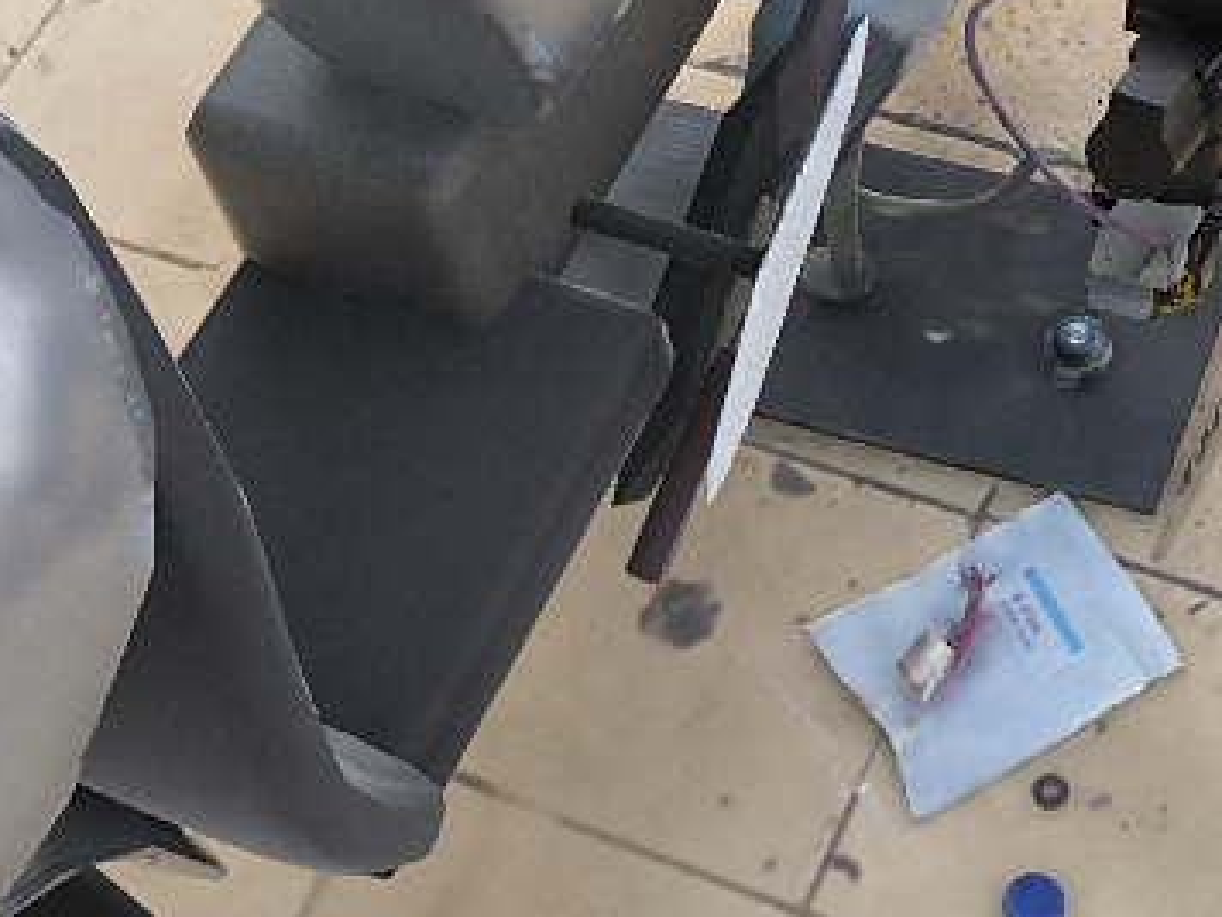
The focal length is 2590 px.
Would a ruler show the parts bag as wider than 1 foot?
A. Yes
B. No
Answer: B
